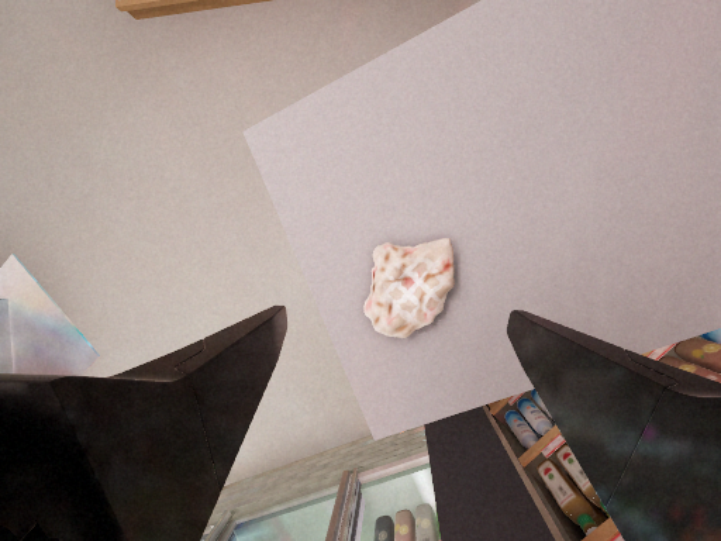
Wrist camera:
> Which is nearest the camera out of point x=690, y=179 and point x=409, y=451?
point x=690, y=179
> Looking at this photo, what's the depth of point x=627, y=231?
0.278 meters
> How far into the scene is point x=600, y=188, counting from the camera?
0.280 meters
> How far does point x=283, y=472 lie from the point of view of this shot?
1.531 meters
